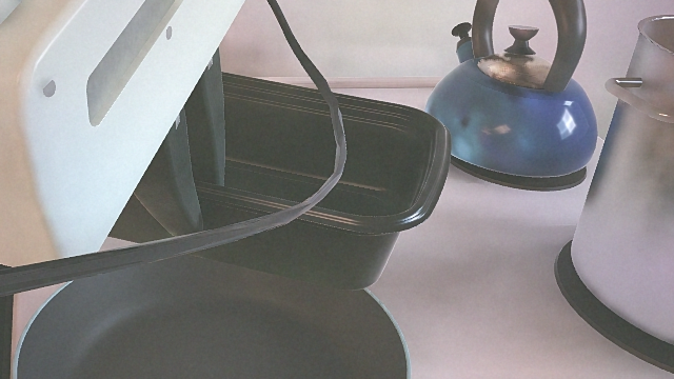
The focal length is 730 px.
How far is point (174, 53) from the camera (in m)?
0.238
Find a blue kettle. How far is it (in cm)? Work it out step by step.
Location: (506, 92)
Edge pixels: (433, 88), (583, 88)
Apparent size = 583 - 433 = 150 px
Physical size ≈ 17.8 cm
Distance from the camera = focal length · physical size / apparent size = 730 · 17.8 / 150 = 86.6 cm
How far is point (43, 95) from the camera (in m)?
0.170
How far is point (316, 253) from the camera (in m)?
0.340
